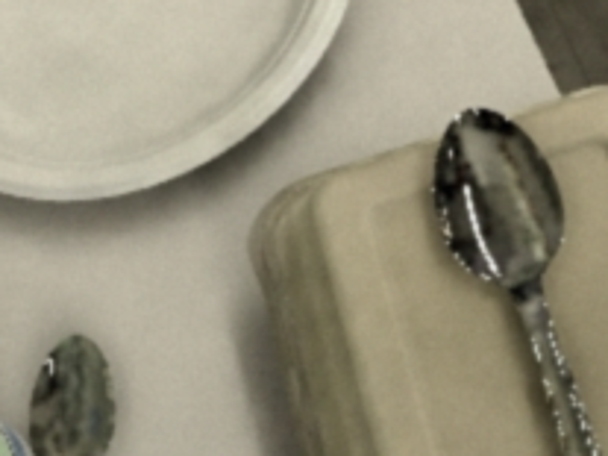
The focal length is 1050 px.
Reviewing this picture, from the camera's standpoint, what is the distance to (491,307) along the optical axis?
12.40 inches

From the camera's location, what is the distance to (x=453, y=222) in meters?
0.321

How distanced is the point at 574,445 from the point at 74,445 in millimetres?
201

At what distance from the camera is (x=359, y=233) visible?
1.081 ft

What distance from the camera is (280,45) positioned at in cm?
44.3

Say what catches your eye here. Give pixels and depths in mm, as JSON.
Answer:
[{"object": "metal spoon", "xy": [512, 228], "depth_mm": 321}]

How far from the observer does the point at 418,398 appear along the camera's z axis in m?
0.306

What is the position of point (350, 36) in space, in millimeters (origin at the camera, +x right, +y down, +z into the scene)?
(20, -82, 453)

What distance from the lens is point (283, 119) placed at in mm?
444

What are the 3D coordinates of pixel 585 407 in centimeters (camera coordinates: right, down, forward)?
(7.9, 5.0, 29.8)

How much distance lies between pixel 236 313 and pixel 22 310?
0.307ft

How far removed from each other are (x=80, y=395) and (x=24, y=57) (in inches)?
6.75

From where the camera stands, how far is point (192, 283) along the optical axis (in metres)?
0.422

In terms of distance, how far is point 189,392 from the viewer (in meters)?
0.404

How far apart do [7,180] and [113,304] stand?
69 mm
